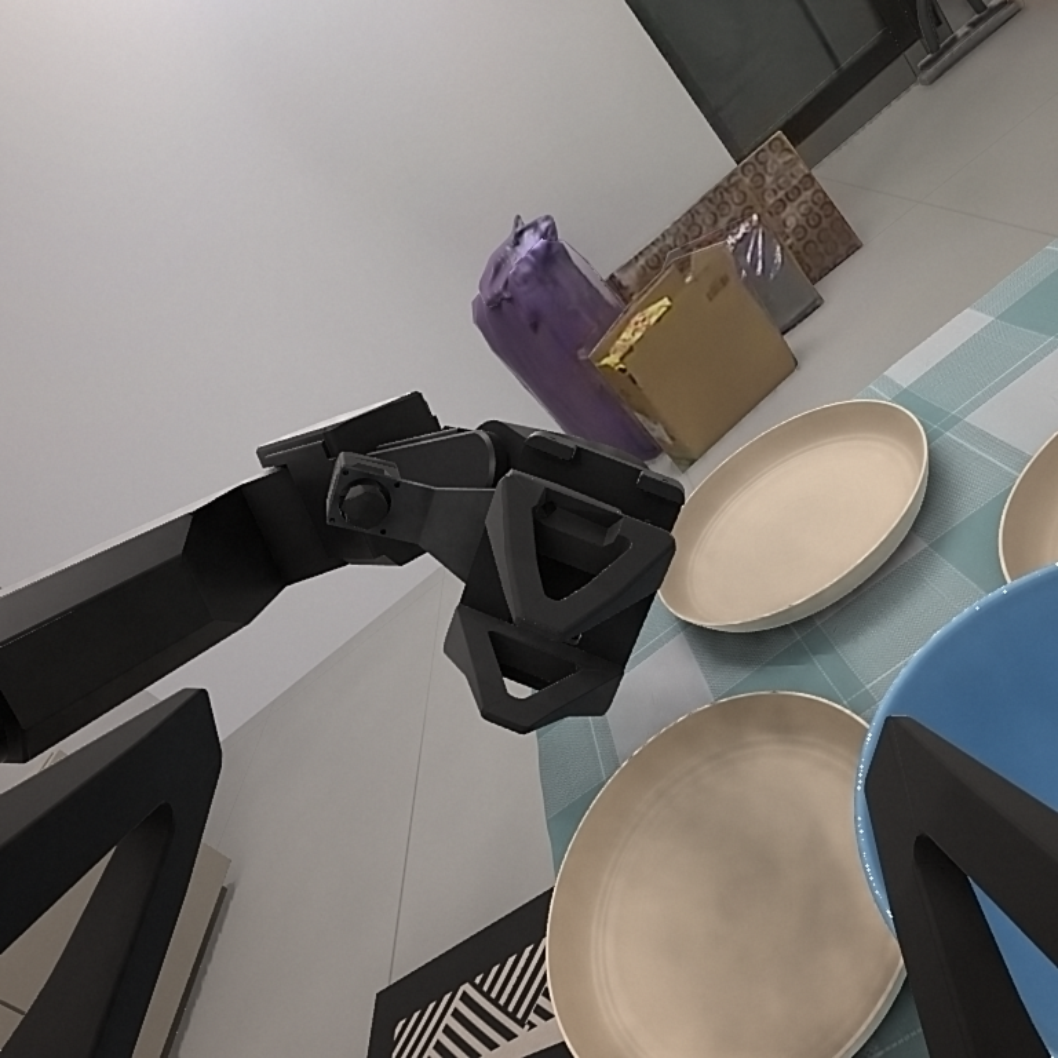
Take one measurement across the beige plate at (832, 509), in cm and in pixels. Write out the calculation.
Physical span ~ 19.8 cm
Opposite edges: (665, 606), (925, 433)
Span in the image = sqrt((925 - 665)**2 + (606 - 433)**2) = 312 px
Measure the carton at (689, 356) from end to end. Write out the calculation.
Physical span ~ 34.4 cm
Opposite edges: (628, 406), (760, 299)
Span in the image = sqrt((760 - 628)**2 + (406 - 299)**2) = 170 px
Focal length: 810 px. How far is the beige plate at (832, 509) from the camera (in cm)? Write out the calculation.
Distance = focal length * physical span / span in the image = 810 * 19.8 / 312 = 51.4 cm
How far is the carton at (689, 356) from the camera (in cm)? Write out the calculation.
Distance = focal length * physical span / span in the image = 810 * 34.4 / 170 = 163.9 cm
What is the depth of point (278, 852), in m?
1.810
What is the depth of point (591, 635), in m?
0.306
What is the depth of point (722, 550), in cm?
59.4
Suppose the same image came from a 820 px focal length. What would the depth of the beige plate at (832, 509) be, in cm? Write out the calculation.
Distance = focal length * physical span / span in the image = 820 * 19.8 / 312 = 52.0 cm
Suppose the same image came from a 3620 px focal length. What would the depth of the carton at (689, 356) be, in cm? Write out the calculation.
Distance = focal length * physical span / span in the image = 3620 * 34.4 / 170 = 732.5 cm
